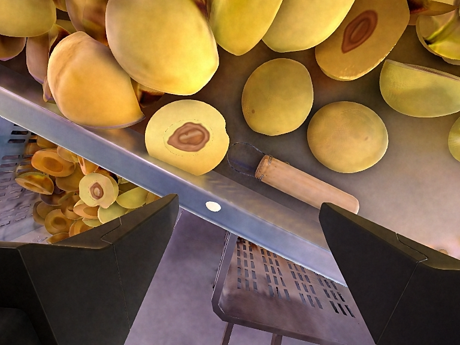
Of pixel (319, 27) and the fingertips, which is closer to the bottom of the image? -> the fingertips
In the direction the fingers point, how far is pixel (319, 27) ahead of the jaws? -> 5.9 centimetres
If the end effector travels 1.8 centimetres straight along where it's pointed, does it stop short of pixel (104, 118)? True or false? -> true
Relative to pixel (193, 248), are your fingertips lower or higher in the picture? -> higher
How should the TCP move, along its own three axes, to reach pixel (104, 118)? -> 9.7 centimetres to the left, 4.2 centimetres up, 4.4 centimetres forward
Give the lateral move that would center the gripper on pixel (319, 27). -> 4.5 centimetres to the right
